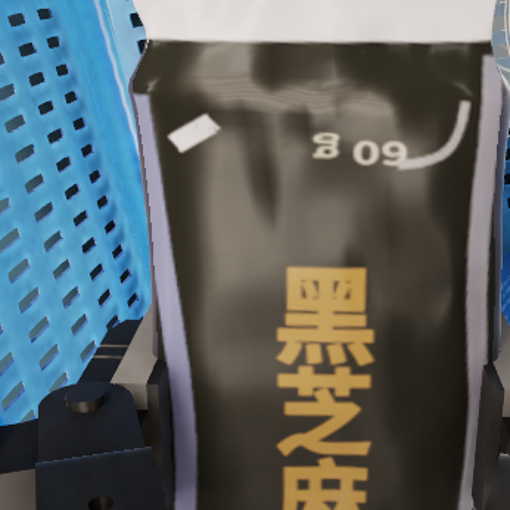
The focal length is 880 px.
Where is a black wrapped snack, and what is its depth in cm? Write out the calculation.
Position in the image: (364, 70)
Endpoints: (148, 258), (502, 239)
Size in the image = sqrt((502 - 148)^2 + (258 - 239)^2) = 355 px
True size: about 4.8 cm
Distance from the camera = focal length * true size / size in the image = 880 * 4.8 / 355 = 11.9 cm
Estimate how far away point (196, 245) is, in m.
0.119
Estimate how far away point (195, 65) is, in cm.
11.1
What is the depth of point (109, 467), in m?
0.090
